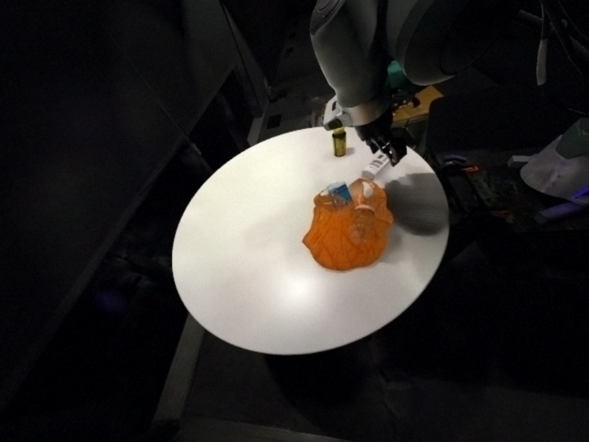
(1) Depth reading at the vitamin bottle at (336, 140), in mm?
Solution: The depth of the vitamin bottle at (336, 140) is 640 mm.
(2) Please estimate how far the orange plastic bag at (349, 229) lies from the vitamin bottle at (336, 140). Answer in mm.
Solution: A string stretched from the orange plastic bag at (349, 229) to the vitamin bottle at (336, 140) would measure 388 mm.
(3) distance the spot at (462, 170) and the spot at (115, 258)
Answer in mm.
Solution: Between the spot at (462, 170) and the spot at (115, 258), the distance is 1638 mm.
